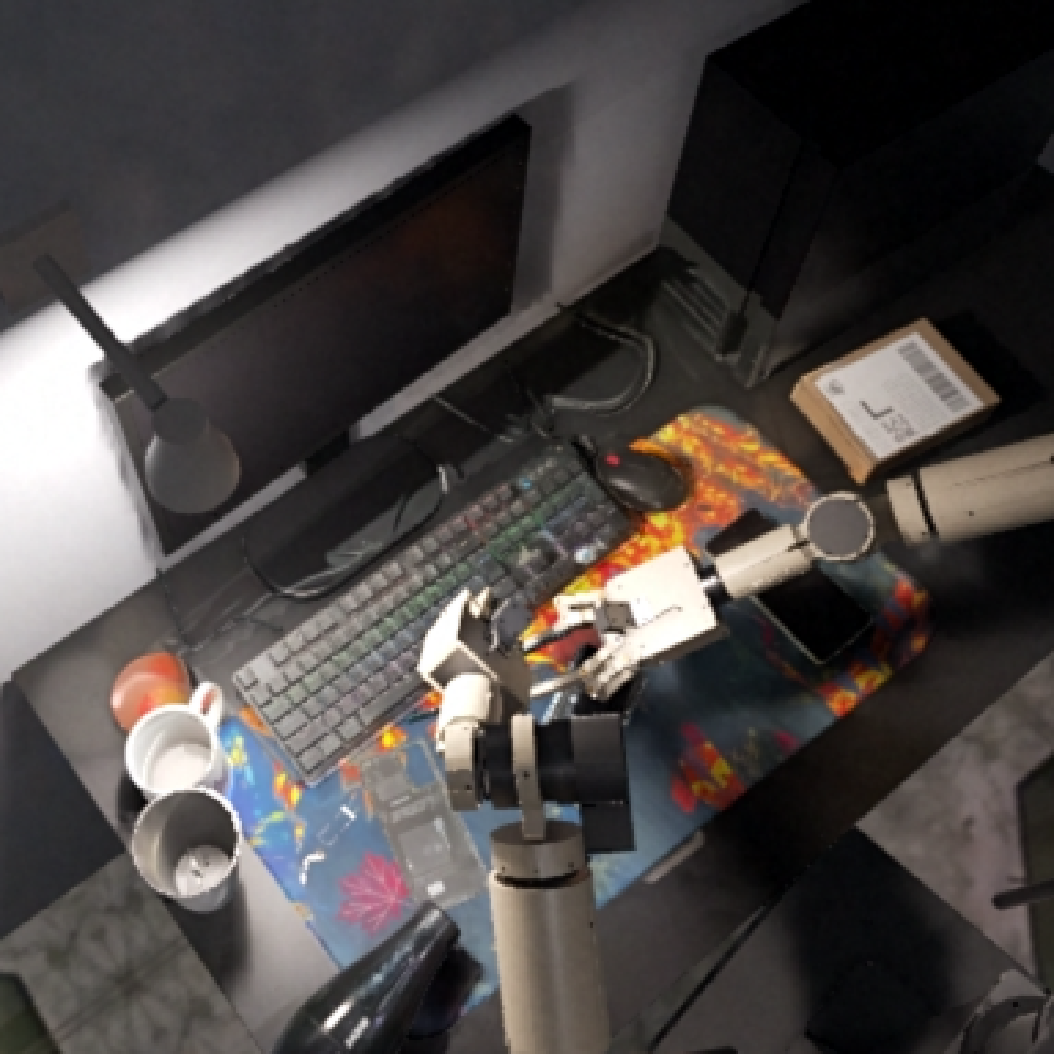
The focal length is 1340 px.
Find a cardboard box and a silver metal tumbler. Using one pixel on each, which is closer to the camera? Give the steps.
Cardboard box: pixel (882, 418), depth ≈ 143.7 cm
Silver metal tumbler: pixel (163, 827), depth ≈ 119.5 cm
Compare the depths: 119.5 < 143.7
Closer to the camera: silver metal tumbler
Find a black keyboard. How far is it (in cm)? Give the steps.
Pixel: (539, 558)
Edge pixels: (269, 730), (600, 481)
Size in the image = √((600 − 269)² + (730 − 481)²) = 414 px
Physical size ≈ 43.1 cm
Depth = focal length × physical size / size in the image = 1340 × 43.1 / 414 = 139.5 cm
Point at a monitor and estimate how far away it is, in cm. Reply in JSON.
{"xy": [338, 352], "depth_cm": 126.0}
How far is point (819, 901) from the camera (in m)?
1.650
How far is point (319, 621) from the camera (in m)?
1.326
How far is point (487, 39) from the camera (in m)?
1.137
